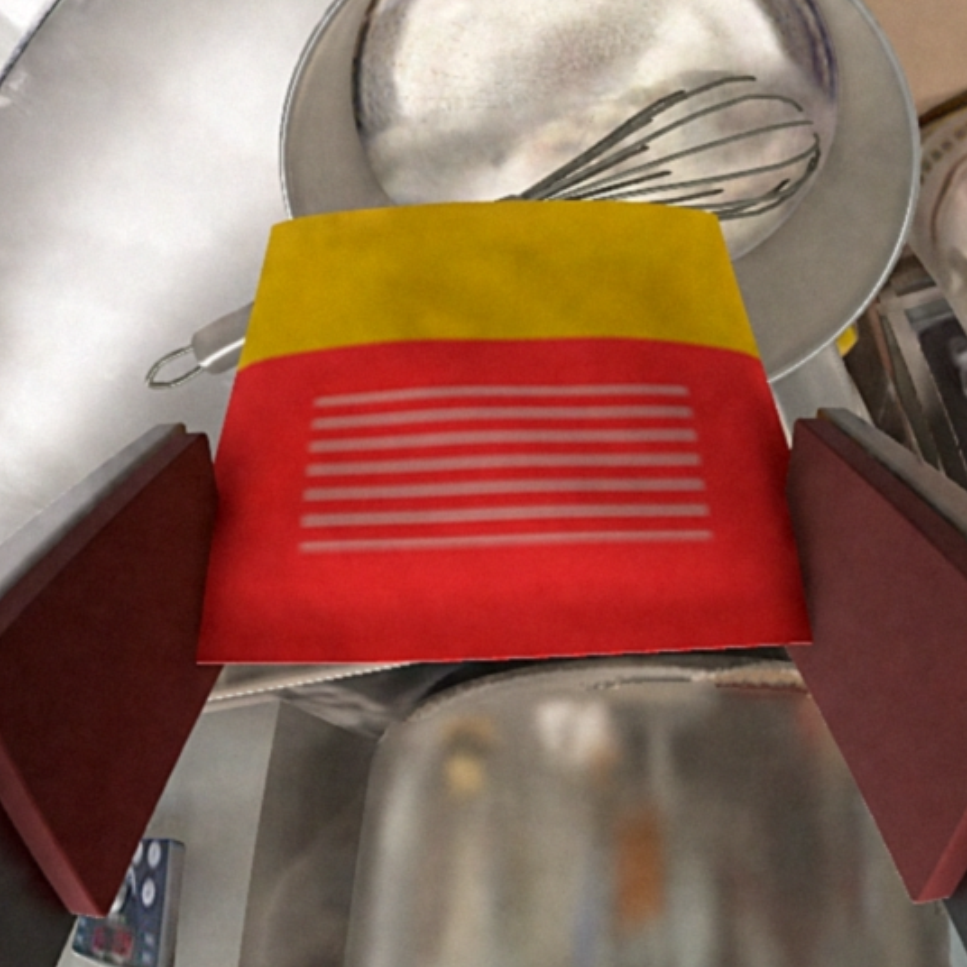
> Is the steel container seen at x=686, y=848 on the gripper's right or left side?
Right, that's it.
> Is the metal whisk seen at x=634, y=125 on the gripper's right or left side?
Right, that's it.
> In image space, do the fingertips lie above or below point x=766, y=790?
In the photo, the fingertips are above point x=766, y=790.
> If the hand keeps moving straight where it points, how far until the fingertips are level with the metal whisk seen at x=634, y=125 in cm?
Approx. 15 centimeters.
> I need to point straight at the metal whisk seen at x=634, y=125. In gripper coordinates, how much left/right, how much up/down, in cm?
It's 4 centimeters to the right and 5 centimeters up in the gripper's frame.
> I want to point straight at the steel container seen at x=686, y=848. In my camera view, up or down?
The answer is down.
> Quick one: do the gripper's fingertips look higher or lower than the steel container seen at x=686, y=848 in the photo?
In the photo, the gripper's fingertips appear higher than the steel container seen at x=686, y=848.
